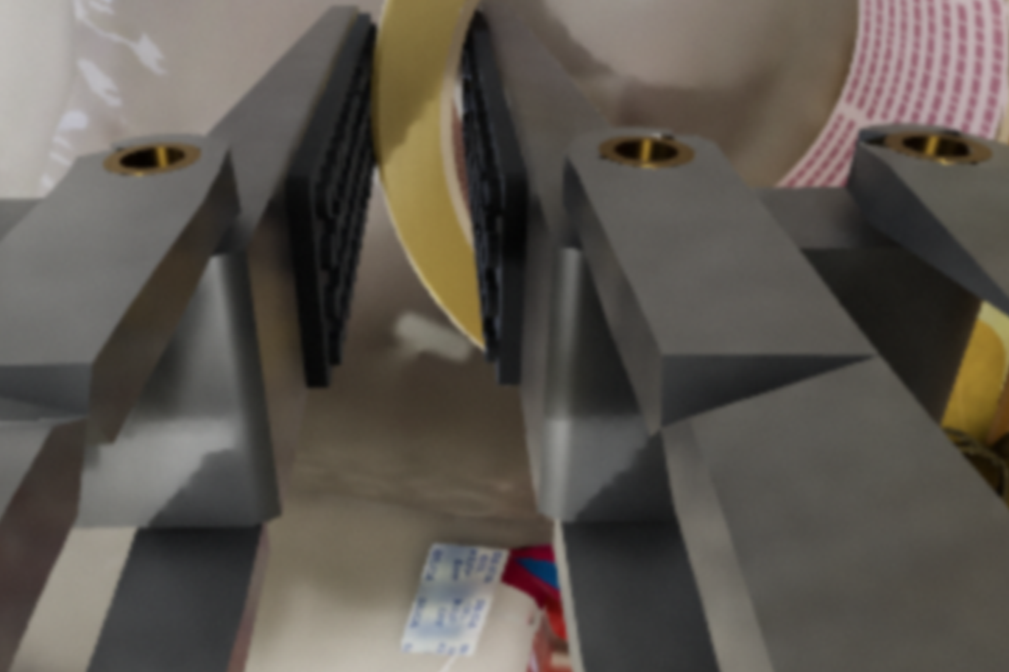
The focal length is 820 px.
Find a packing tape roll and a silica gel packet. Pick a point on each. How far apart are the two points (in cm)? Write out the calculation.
Packing tape roll: pixel (1007, 62), depth ≈ 11.0 cm
Silica gel packet: pixel (444, 589), depth ≈ 26.4 cm
Difference in the image plane ≈ 14.9 cm
Depth difference = 26.4 − 11.0 = 15.4 cm
Straight-line distance = √(difference in the image plane² + depth difference²) = √(14.9² + 15.4²) = 21.4 cm
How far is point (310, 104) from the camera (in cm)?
7.9
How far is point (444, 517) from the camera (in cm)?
25.9
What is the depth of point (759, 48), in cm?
19.2
